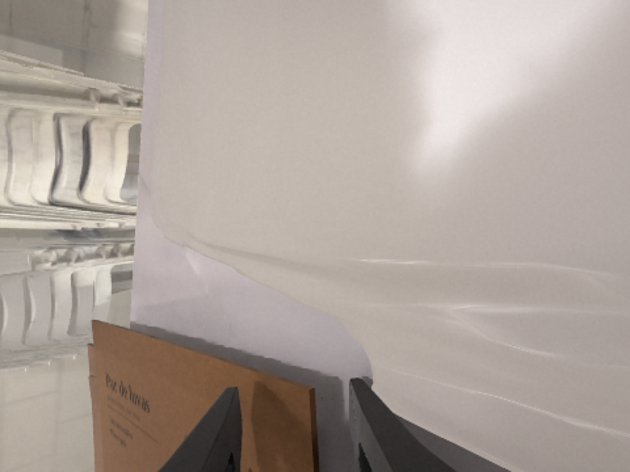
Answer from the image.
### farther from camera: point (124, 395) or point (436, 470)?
point (124, 395)

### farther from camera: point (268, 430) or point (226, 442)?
point (268, 430)

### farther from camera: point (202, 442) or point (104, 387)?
point (104, 387)

